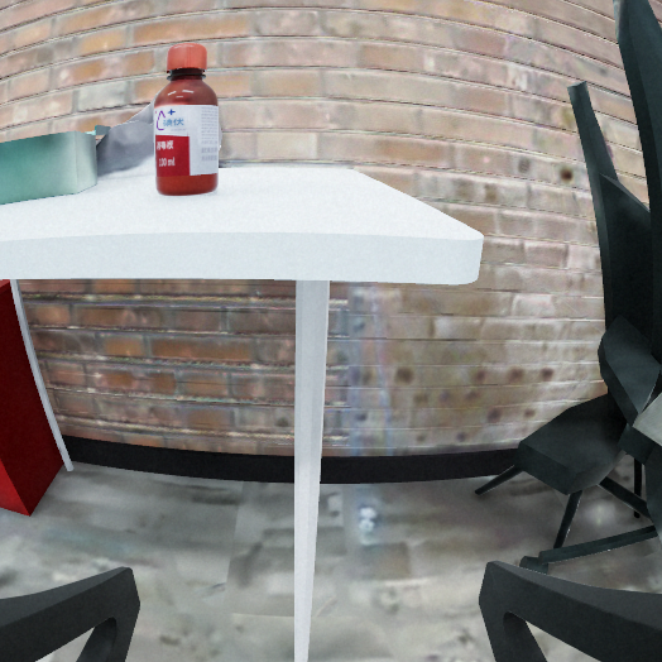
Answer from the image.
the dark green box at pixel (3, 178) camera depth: 284 millimeters.
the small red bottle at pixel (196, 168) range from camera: 251 millimeters.
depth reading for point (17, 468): 736 millimeters.
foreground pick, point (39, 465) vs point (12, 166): Point (12, 166).
